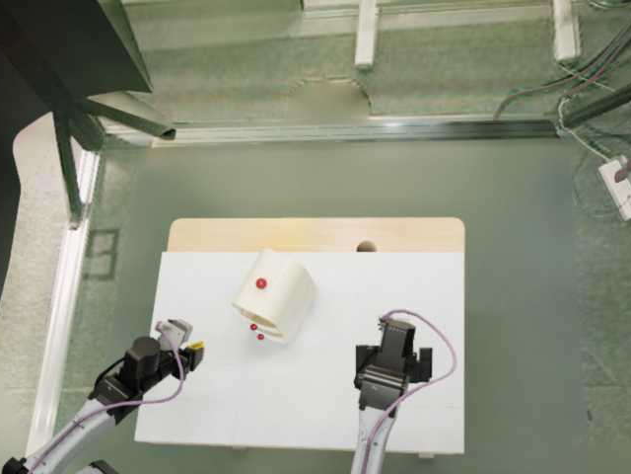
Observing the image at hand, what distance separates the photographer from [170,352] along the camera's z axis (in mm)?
1666

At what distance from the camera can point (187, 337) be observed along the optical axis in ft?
5.564

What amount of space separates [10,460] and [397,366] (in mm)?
747

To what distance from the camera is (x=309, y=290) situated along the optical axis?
191.2 centimetres

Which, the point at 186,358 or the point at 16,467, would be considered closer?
the point at 16,467

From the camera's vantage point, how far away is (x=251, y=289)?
1794mm

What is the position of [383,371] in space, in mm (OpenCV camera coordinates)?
(116, 231, 1336)

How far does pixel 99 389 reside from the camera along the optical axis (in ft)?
5.203

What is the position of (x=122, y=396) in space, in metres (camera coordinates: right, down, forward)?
(-0.387, 0.320, 1.579)

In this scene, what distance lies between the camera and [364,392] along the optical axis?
4.352ft

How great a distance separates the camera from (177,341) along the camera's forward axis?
1.679 m

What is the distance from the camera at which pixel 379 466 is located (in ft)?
4.341

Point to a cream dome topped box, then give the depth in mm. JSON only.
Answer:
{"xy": [278, 289], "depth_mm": 1788}

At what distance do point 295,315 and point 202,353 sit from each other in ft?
0.833

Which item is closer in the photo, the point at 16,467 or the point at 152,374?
the point at 16,467

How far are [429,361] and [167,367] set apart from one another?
570 mm

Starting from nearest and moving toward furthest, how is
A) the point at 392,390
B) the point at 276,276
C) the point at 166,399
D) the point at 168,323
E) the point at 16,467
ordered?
1. the point at 392,390
2. the point at 16,467
3. the point at 166,399
4. the point at 168,323
5. the point at 276,276
